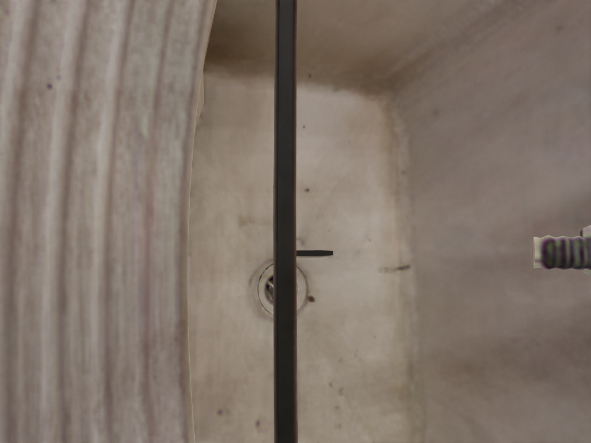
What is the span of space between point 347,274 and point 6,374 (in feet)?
1.180

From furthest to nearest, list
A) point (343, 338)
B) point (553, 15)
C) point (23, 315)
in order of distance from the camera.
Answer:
point (343, 338) > point (553, 15) > point (23, 315)

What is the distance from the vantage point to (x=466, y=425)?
479 millimetres

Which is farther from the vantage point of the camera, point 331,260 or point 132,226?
point 331,260

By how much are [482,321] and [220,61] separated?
1.086 ft

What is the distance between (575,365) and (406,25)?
30.6 cm

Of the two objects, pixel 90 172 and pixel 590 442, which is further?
pixel 590 442

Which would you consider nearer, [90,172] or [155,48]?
[90,172]

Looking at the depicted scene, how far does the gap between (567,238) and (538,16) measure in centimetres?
27.9

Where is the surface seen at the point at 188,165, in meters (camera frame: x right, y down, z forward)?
(-0.062, -0.032, 0.313)

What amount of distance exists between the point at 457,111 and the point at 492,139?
0.176 feet

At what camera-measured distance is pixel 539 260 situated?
0.208 metres

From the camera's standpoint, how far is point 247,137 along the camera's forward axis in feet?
1.696

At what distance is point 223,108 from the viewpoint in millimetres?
509

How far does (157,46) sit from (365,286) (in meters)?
0.333

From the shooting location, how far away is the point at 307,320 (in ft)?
1.730

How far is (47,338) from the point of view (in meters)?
0.239

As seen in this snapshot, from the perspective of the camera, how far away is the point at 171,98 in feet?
0.996

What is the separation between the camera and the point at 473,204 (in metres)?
0.475

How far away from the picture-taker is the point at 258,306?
0.511m

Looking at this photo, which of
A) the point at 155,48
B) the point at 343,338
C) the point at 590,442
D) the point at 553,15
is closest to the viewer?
the point at 155,48

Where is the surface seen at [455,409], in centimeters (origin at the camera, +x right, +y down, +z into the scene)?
(14.6, 17.1, 49.1)

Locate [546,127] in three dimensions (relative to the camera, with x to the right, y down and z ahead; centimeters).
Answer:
(19.0, -7.1, 40.7)
